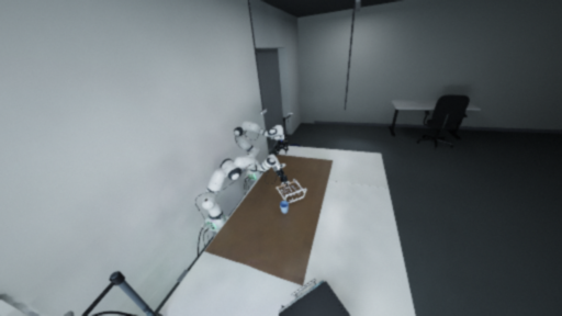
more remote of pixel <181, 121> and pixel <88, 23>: Pixel <181, 121>.
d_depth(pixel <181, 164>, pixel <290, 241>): 0.42 m.
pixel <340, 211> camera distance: 1.65 m.
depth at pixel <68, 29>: 1.04 m.
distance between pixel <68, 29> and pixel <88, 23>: 0.12 m.
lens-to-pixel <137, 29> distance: 1.36 m.
